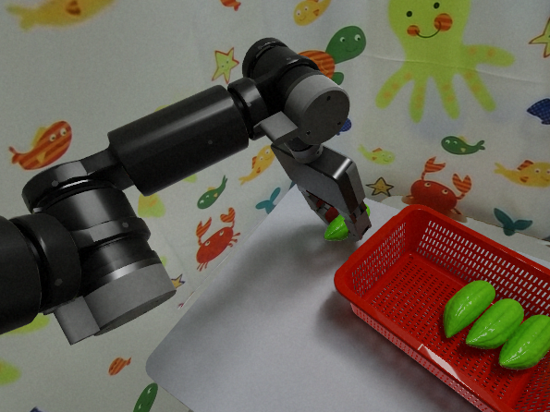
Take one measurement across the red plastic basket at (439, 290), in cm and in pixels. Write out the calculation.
Physical size ~ 24.9 cm
Edges: (438, 377), (505, 246)
Size in pixels = sqrt((505 - 438)**2 + (377 - 246)**2) = 147 px
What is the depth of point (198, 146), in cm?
31.0
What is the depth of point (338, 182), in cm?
48.3
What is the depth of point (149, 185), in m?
0.310
